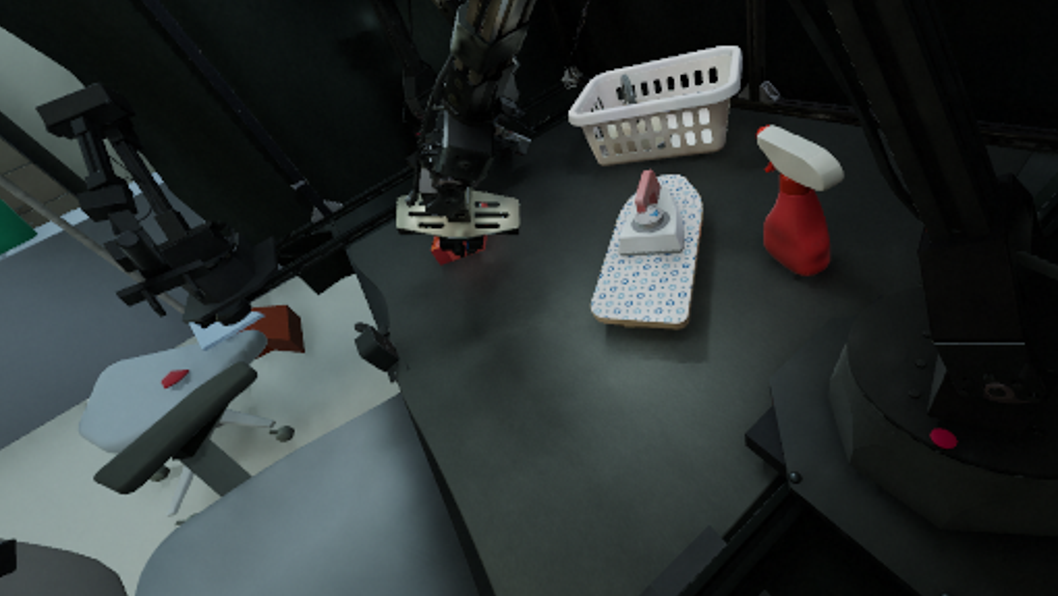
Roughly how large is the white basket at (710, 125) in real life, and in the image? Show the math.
True size ~ 24.2 cm
Edges: (583, 128), (734, 95)
Size in pixels = sqrt((734 - 583)**2 + (128 - 95)**2) = 155 px
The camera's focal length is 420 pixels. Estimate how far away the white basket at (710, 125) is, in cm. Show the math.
Distance = focal length * true size / size in pixels = 420 * 24.2 / 155 = 65.6 cm
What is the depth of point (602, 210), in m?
0.67
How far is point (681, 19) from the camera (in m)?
0.80
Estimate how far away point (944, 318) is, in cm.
18.1
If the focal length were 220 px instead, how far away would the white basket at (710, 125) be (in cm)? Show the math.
Distance = focal length * true size / size in pixels = 220 * 24.2 / 155 = 34.3 cm
